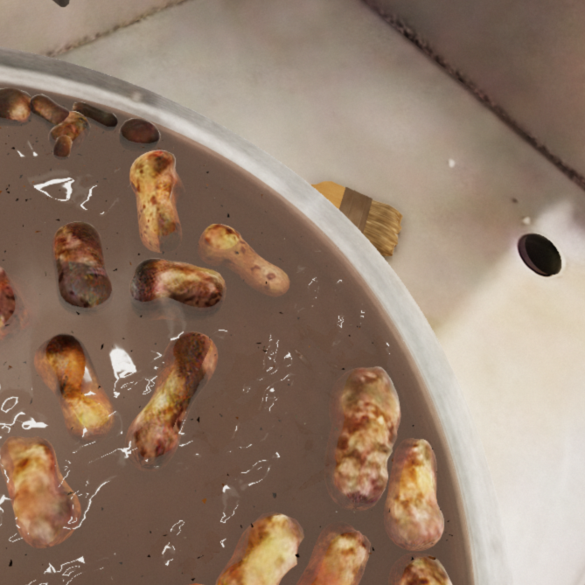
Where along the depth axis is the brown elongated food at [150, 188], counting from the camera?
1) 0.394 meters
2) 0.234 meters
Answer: 1)
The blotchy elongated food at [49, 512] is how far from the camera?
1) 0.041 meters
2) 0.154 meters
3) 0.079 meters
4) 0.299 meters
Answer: 4)
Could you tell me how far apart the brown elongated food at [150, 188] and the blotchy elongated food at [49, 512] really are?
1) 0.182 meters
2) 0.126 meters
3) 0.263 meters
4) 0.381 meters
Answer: 1)
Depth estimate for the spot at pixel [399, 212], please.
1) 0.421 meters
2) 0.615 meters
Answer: 2)
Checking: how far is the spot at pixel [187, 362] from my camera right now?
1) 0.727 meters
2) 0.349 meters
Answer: 2)
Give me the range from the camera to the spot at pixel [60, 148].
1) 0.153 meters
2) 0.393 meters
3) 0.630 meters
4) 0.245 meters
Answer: 2)
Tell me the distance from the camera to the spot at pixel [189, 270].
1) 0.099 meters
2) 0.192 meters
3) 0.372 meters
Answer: 3)
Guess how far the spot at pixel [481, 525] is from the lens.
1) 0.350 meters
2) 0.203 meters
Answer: 1)
